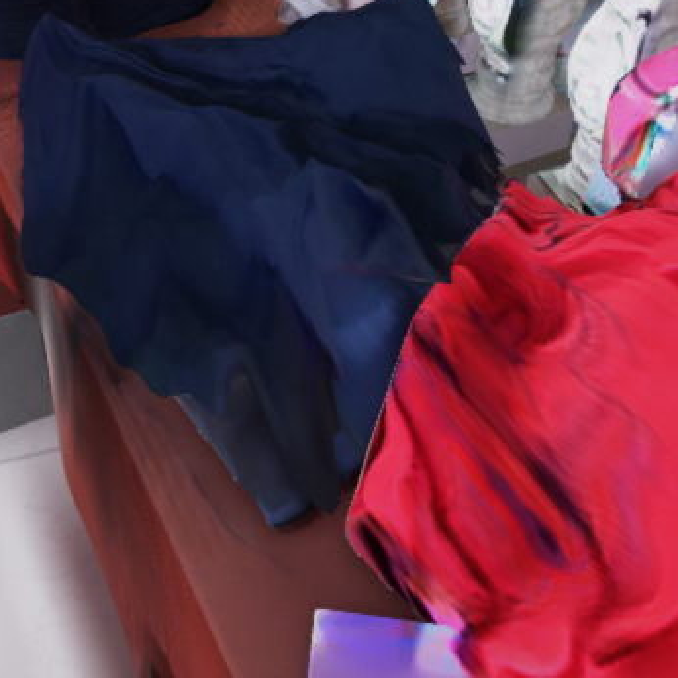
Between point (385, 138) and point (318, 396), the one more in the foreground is point (318, 396).
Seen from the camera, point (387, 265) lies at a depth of 120 cm.
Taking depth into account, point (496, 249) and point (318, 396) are 22 cm apart.
